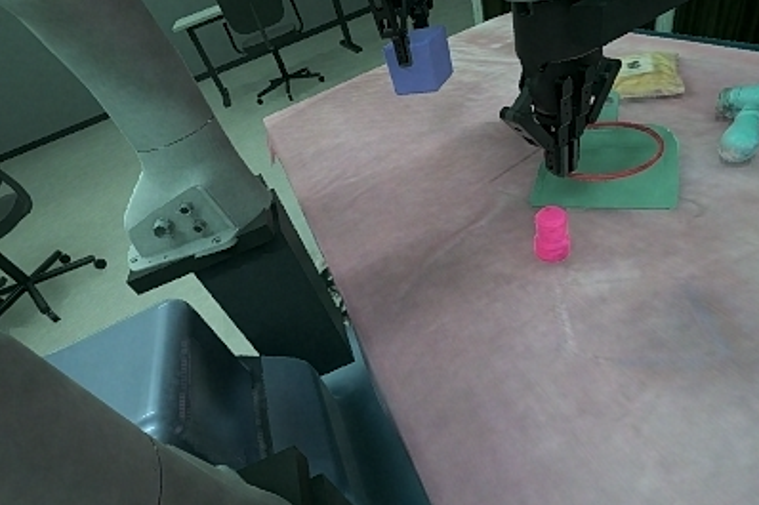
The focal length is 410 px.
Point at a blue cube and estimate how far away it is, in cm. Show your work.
Location: (430, 79)
Endpoints: (412, 30), (424, 93)
Span in the image = sqrt((424 - 412)^2 + (93 - 30)^2) = 64 px
Real span: about 8.7 cm
Depth = focal length * real span / span in the image = 410 * 8.7 / 64 = 55.7 cm
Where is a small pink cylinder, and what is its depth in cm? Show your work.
Location: (550, 246)
Endpoints: (552, 206), (552, 262)
Span in the image = 262 - 206 = 56 px
Real span: about 5.5 cm
Depth = focal length * real span / span in the image = 410 * 5.5 / 56 = 40.3 cm
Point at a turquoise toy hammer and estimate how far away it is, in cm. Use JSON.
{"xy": [746, 100], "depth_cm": 46.2}
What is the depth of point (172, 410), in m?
0.37
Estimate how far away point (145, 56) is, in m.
0.45
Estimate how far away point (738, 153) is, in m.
0.42
